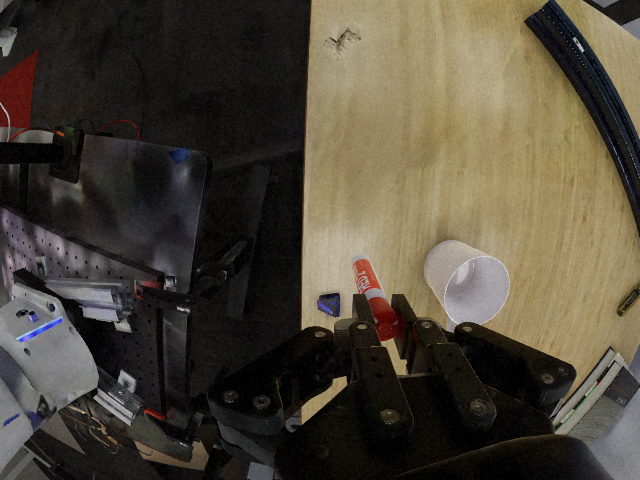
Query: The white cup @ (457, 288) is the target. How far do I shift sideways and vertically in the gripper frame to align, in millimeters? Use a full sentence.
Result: To line the gripper up with the white cup @ (457, 288) in its own frame, it should move 124 mm to the right and 48 mm down.
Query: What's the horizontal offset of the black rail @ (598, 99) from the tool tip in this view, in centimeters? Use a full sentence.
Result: I need to move sideways to line up with the black rail @ (598, 99), and the move is 33.5 cm to the right.
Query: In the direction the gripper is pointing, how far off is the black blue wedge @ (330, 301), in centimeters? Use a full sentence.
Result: Depth-wise, along the approach, the black blue wedge @ (330, 301) lies in front of the fingers by 15.3 cm.
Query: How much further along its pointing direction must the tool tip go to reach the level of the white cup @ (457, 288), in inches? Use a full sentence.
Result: The gripper's remaining advance to be level with the white cup @ (457, 288) is 5.8 in.
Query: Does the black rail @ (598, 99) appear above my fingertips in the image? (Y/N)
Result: Y.
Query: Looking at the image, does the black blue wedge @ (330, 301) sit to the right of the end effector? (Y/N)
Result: N
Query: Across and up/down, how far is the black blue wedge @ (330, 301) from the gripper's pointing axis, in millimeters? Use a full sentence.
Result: The sideways and vertical offset from the gripper's axis to the black blue wedge @ (330, 301) is 28 mm to the left and 63 mm down.
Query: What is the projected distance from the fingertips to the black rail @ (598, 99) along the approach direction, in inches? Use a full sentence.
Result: For the fingertips to be even with the black rail @ (598, 99), the arm must advance 4.7 in.
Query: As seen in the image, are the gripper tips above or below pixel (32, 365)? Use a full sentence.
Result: The gripper tips appear above pixel (32, 365) in the image.
